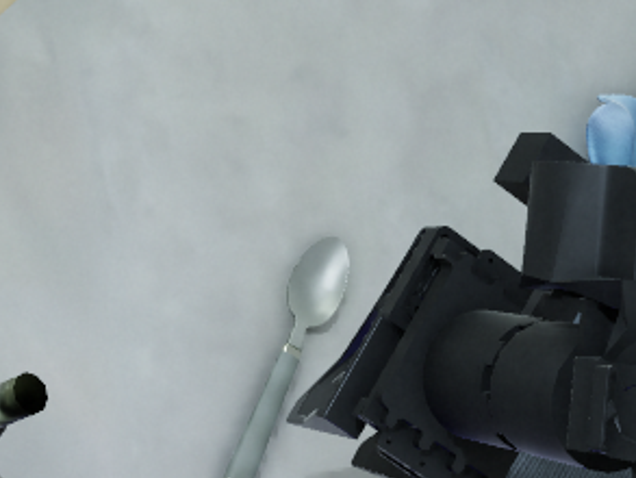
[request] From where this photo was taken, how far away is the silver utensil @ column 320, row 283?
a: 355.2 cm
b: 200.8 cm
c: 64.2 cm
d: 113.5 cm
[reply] d
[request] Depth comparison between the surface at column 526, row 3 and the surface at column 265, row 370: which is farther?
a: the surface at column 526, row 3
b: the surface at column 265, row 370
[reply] a
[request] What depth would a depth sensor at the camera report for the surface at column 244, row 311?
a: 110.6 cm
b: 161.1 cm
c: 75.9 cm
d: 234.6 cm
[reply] a
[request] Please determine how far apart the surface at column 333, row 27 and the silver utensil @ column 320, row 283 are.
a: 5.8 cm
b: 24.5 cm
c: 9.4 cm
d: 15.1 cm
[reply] d
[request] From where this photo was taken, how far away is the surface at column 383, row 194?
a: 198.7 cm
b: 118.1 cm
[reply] b
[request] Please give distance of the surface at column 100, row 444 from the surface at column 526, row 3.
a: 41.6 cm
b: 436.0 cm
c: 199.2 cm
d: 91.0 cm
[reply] a
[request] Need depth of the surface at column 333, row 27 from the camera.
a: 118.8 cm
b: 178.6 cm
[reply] a
